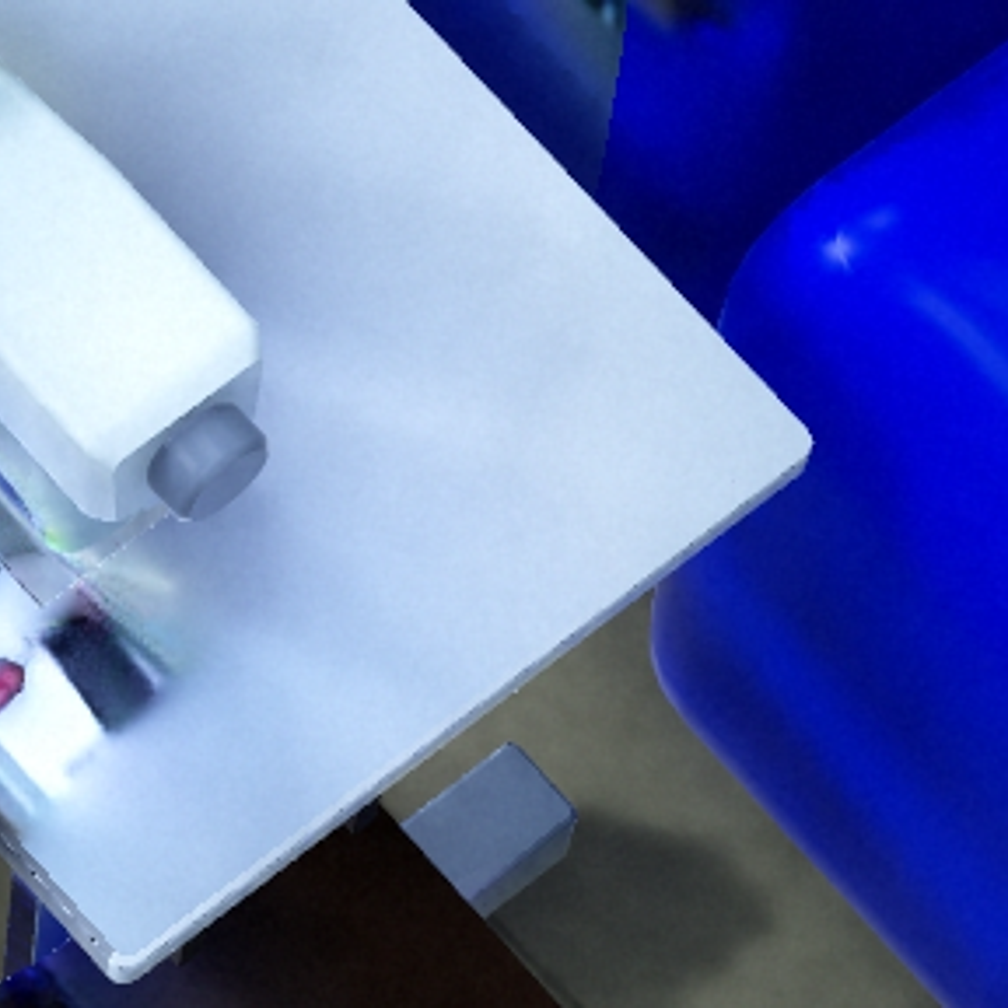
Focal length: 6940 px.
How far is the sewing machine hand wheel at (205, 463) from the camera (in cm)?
434.5
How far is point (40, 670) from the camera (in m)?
4.459
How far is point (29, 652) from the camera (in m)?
4.464
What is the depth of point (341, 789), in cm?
443.6
